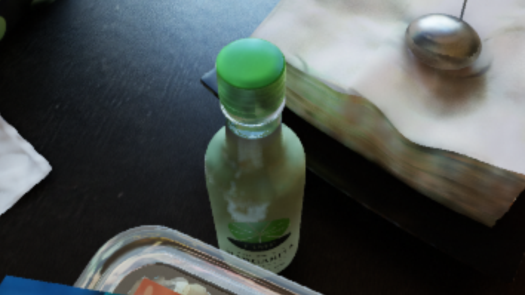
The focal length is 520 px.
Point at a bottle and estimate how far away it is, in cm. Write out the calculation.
Position in the image: (242, 190)
Edges: (207, 186), (303, 186)
Span in pixels = 303 − 207 = 96 px
Physical span ≈ 4.4 cm
Distance from the camera = focal length × physical span ÷ span in pixels = 520 × 4.4 ÷ 96 = 23.8 cm
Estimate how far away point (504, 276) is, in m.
0.26
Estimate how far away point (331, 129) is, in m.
0.30
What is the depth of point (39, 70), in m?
0.40
